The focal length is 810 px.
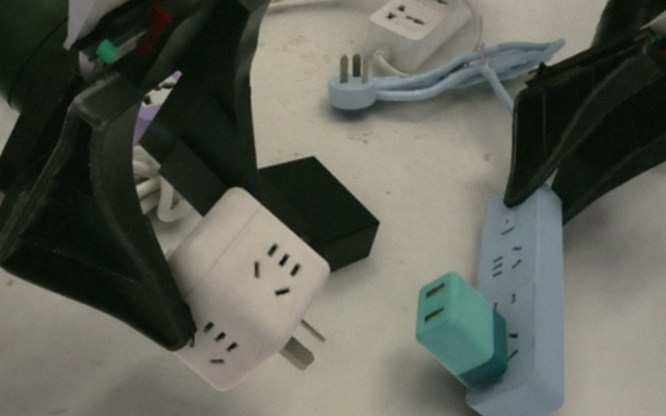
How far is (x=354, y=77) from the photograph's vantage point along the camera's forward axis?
2.044 feet

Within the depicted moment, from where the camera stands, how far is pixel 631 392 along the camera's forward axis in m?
0.47

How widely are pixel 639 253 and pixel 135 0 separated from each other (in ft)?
1.34

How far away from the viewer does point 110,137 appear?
25.5 centimetres

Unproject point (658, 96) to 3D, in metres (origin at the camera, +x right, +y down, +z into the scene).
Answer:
(0.200, -0.068, 0.508)

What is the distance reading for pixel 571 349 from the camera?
48.5cm

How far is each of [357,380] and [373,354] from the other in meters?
0.02

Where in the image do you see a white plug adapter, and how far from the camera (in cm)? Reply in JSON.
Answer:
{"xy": [232, 283], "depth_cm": 31.9}

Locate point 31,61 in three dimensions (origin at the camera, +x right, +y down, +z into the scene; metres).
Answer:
(-0.109, -0.053, 0.291)

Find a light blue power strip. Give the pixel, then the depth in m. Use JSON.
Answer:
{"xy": [525, 387], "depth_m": 0.401}

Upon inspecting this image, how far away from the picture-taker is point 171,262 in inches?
12.47

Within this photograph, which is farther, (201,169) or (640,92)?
(640,92)

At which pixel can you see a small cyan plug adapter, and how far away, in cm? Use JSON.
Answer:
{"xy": [456, 335], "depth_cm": 40.1}

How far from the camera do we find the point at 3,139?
0.53m

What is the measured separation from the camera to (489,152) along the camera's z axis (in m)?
0.62

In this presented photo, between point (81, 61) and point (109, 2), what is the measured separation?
0.02m

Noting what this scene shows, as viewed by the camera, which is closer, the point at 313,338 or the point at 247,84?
the point at 247,84

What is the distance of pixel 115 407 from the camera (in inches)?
15.70

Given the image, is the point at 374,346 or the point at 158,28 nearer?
the point at 158,28

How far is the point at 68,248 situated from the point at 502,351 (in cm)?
22.7
